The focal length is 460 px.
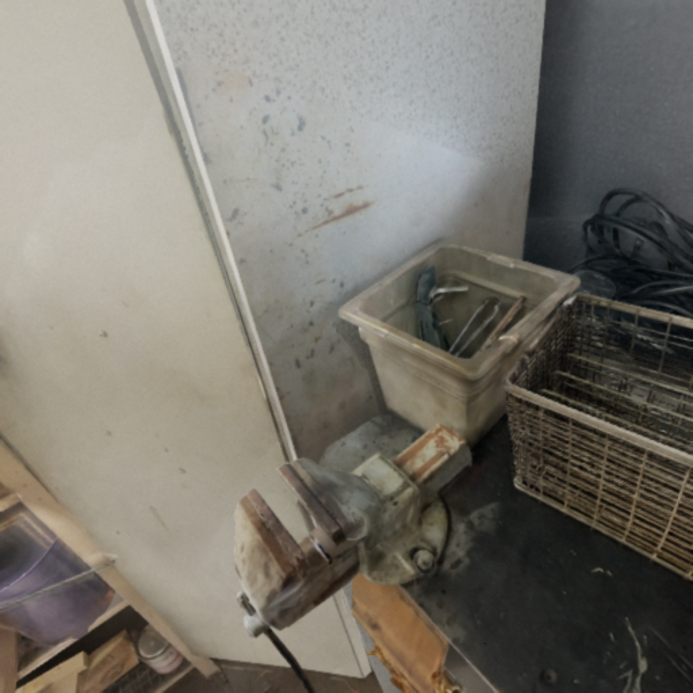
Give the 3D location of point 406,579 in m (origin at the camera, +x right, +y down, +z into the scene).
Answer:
(0.054, 0.209, 0.416)

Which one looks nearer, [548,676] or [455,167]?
[548,676]

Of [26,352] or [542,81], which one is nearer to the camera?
[26,352]

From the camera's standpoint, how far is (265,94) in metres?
0.386

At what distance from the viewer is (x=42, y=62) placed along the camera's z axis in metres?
0.377

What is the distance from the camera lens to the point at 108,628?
1.472 m

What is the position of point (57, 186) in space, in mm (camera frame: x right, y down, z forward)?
(-277, -154, 445)

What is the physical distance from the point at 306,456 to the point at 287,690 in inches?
44.32

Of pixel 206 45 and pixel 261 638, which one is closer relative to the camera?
pixel 206 45

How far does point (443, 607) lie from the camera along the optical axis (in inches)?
15.63

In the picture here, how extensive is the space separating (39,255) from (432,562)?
0.506 metres

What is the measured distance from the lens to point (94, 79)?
380 millimetres

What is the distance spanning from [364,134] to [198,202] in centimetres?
17.2

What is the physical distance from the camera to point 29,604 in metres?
0.899

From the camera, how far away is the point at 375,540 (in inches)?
16.23

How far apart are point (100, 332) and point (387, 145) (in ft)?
1.291

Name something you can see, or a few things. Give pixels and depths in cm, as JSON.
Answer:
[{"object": "scraper", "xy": [425, 318], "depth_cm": 55.1}, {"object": "wire basket", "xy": [638, 440], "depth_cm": 31.3}, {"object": "bench vice", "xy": [353, 509], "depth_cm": 36.5}, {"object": "cable coil", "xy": [642, 294], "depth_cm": 55.3}]

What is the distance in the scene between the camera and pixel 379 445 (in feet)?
1.777
